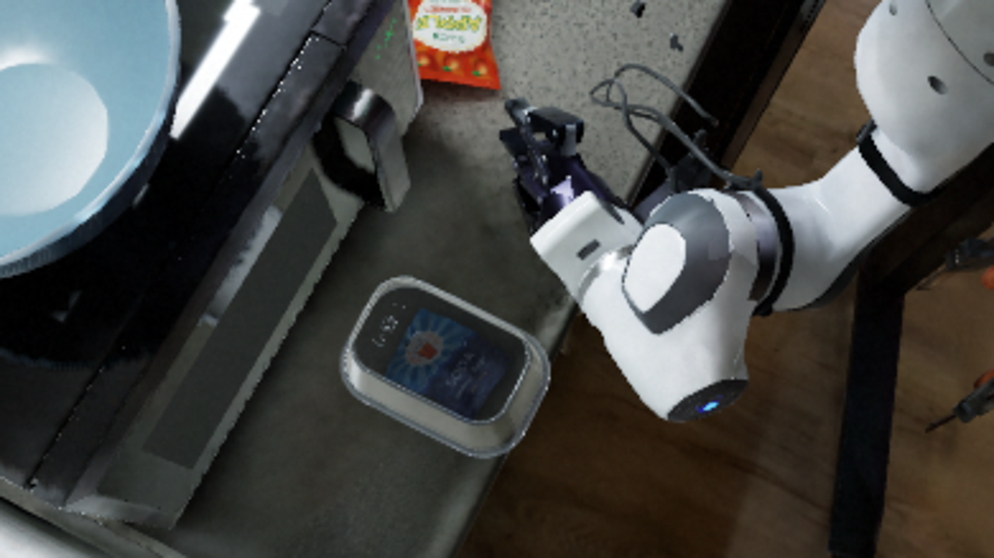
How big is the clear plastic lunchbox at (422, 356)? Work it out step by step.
True size ≈ 19.3 cm
Edges: (354, 322), (534, 412)
Size in pixels = √((534 − 354)² + (412 − 322)²) = 201 px
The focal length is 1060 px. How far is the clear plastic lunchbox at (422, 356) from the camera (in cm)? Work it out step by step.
Depth = focal length × true size / size in pixels = 1060 × 19.3 / 201 = 101.8 cm
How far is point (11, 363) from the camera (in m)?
0.737
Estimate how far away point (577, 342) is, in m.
1.927
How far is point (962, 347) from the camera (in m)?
1.943
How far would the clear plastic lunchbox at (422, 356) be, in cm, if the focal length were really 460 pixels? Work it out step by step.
Depth = focal length × true size / size in pixels = 460 × 19.3 / 201 = 44.2 cm
